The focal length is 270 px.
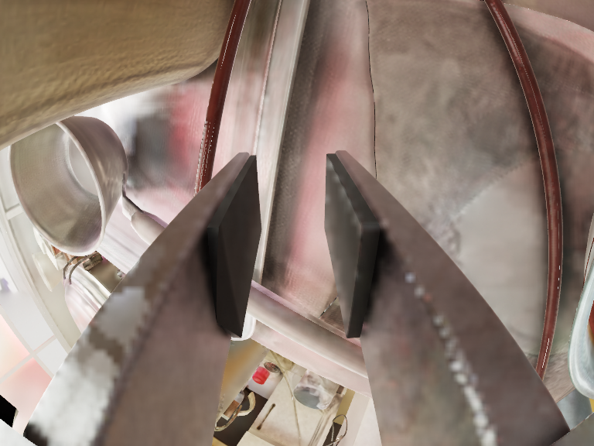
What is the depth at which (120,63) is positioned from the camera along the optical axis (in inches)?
2.92

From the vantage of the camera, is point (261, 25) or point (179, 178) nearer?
point (261, 25)

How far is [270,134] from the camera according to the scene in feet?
0.41

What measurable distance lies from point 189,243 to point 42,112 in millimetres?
88

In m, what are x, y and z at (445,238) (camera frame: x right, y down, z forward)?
(0.075, 0.008, 0.123)

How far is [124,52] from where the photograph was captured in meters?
0.07

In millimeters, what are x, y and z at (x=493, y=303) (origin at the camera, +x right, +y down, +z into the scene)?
(112, 46, 123)

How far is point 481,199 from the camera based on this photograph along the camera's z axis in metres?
0.11

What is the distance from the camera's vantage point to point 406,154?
0.12m

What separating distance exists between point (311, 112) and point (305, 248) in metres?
0.08

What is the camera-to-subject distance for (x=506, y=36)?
64 mm

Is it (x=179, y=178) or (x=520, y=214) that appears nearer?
(x=520, y=214)

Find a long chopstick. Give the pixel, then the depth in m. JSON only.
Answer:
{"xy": [545, 145], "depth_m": 0.074}

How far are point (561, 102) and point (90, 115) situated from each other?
1.190ft

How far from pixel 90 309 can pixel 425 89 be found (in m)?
0.42

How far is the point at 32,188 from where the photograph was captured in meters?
0.17

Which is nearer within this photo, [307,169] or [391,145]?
[391,145]

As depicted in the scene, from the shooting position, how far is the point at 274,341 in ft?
0.72

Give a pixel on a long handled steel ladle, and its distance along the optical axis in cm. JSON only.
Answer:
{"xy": [63, 161], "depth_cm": 19.7}
